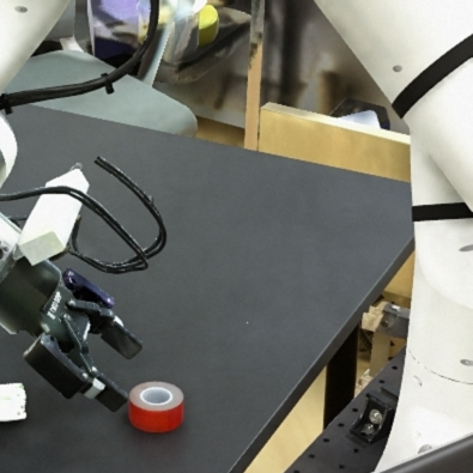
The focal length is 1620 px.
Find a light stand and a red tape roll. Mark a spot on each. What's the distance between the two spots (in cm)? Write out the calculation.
Light stand: pixel (258, 22), depth: about 266.3 cm
Red tape roll: pixel (149, 401), depth: about 155.3 cm
Gap in the image plane: about 58.7 cm
Depth gap = 266.3 - 155.3 = 111.0 cm
Distance = sqrt(gap in the image plane^2 + depth gap^2) = sqrt(58.7^2 + 111.0^2) = 125.6 cm
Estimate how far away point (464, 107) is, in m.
1.11
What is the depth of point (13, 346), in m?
1.66
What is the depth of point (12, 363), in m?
1.64
